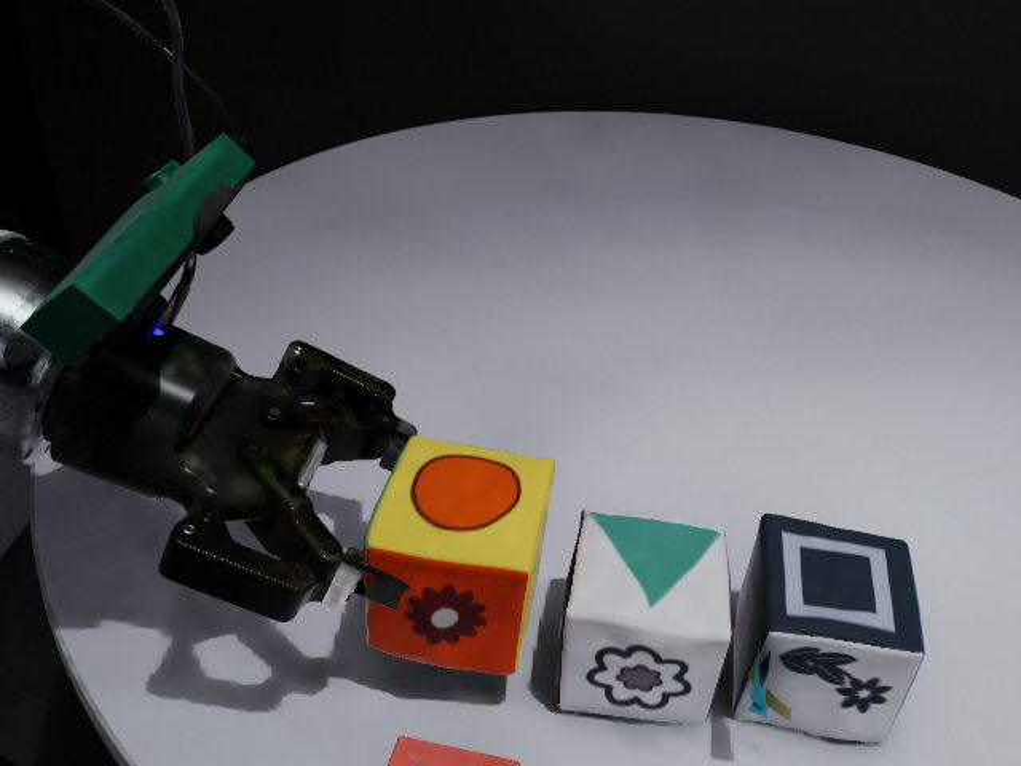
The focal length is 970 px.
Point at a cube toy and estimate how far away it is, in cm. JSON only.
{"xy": [632, 570], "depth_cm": 46.4}
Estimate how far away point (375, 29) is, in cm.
122.1
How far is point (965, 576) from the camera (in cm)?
59.9
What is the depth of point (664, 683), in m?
0.467
